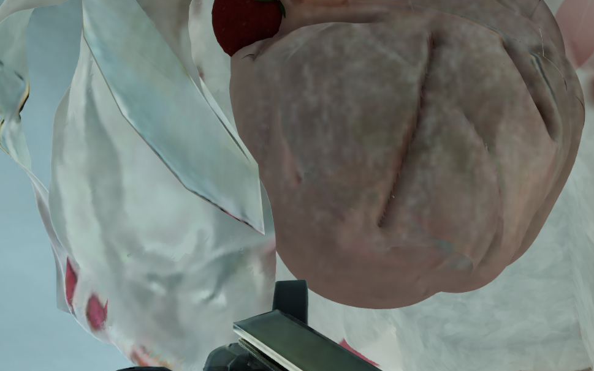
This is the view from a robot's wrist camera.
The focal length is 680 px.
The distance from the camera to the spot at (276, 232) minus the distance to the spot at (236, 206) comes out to 6.4 centimeters.
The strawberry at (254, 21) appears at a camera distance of 31.8 centimeters.
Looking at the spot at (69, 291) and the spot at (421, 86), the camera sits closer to the spot at (69, 291).
